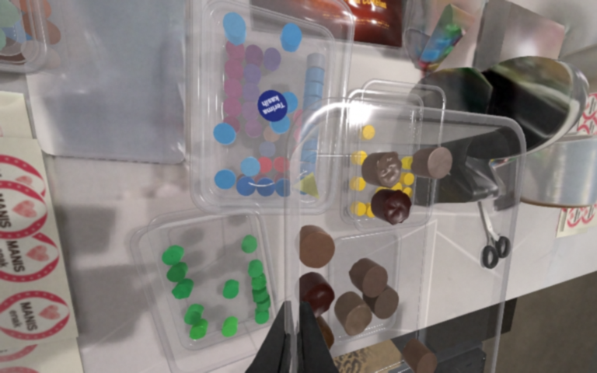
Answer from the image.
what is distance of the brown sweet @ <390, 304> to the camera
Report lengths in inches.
3.9in
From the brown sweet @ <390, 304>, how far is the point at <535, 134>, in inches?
8.4in
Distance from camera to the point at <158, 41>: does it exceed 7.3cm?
Yes
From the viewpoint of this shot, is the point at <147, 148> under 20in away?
Yes
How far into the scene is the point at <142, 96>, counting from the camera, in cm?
16.9cm
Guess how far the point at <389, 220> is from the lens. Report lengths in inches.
3.7in
